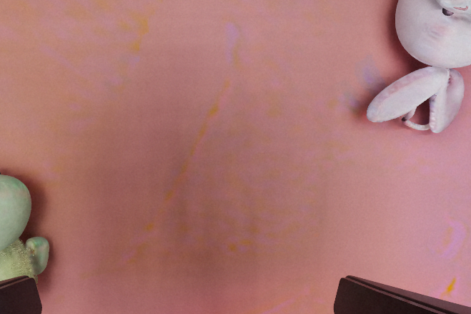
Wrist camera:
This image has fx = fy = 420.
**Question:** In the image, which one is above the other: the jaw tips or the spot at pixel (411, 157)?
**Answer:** In the image, the spot at pixel (411, 157) is above the jaw tips.

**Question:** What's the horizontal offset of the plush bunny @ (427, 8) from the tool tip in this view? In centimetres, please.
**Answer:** 8 centimetres to the right to line up with the plush bunny @ (427, 8).

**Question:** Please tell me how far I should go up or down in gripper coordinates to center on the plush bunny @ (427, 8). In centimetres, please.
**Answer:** The gripper's vertical error to the plush bunny @ (427, 8), expressed in its own frame, is 5 centimetres up.

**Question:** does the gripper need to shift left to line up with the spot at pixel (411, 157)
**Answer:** No

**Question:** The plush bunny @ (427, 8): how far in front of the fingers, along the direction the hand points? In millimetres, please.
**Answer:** I'd say 79 millimetres.

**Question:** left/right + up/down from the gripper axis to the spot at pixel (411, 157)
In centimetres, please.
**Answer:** The alignment correction needed for the spot at pixel (411, 157) in the gripper frame is 10 centimetres to the right and 2 centimetres down.

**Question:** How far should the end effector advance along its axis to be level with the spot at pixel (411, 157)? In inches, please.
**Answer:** About 3 inches.

